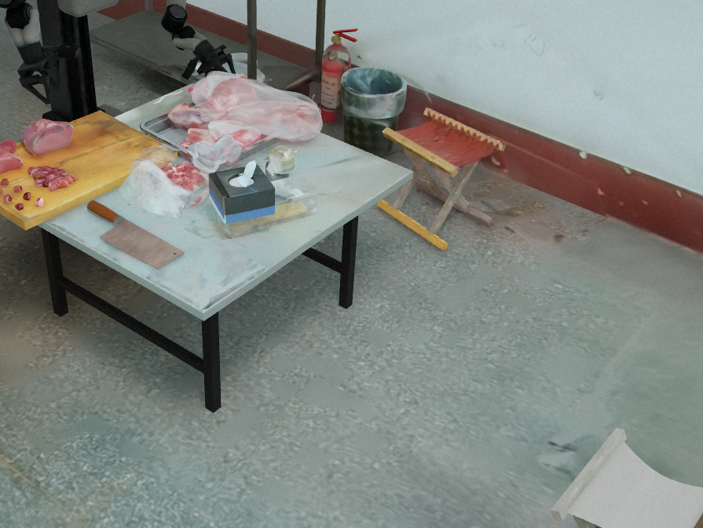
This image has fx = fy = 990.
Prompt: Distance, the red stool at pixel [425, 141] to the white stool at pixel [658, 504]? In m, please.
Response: Around 1.48 metres

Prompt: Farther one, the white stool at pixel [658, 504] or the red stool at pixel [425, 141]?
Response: The red stool

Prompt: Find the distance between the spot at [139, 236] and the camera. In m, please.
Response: Around 2.31 metres

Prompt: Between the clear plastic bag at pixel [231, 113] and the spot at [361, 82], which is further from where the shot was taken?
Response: The spot at [361, 82]

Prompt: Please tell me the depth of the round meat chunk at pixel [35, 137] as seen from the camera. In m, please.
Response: Around 2.53 metres

